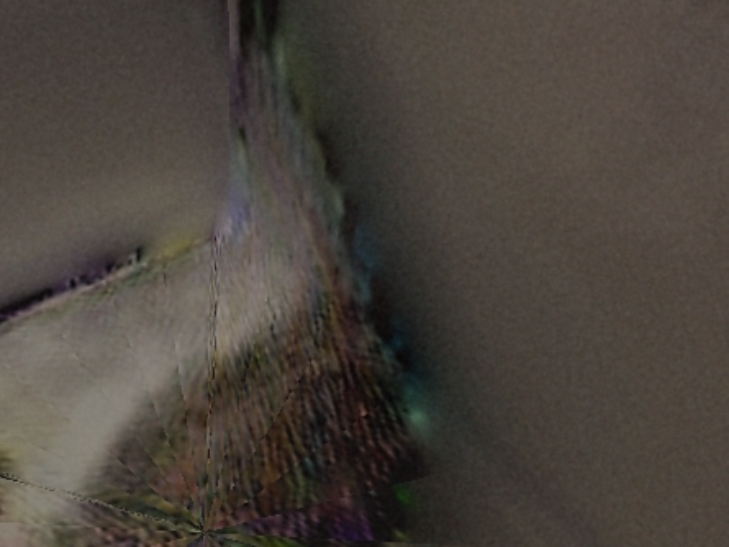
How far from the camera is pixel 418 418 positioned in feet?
0.516

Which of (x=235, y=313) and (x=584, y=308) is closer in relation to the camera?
(x=584, y=308)

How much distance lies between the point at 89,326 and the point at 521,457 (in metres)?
0.137

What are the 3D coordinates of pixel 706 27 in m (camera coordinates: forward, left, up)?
(0.084, -0.051, 0.036)

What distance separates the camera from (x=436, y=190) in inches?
5.27

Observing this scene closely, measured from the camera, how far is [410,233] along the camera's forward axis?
0.478 feet

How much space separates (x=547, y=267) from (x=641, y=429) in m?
0.041

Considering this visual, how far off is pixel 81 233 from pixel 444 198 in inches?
4.85

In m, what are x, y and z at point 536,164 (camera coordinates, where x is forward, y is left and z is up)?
(0.112, -0.035, 0.021)

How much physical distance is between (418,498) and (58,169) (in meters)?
0.143

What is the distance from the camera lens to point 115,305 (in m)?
0.176

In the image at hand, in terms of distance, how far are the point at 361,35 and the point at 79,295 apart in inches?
4.66

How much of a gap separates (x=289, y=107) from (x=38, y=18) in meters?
0.064

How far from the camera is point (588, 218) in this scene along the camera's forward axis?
0.349 feet

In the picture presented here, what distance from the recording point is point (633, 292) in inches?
4.09

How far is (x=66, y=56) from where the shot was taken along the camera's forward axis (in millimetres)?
156

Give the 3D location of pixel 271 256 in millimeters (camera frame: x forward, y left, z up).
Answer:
(196, 33, 5)

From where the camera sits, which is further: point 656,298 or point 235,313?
point 235,313

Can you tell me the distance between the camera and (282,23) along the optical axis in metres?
0.156

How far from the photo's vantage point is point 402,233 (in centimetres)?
14.8
